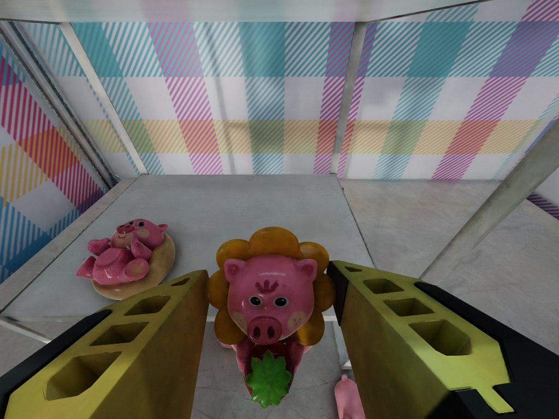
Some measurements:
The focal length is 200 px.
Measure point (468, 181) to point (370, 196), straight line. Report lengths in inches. 12.4
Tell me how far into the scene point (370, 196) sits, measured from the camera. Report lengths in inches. 20.1
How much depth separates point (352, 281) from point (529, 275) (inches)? 10.5
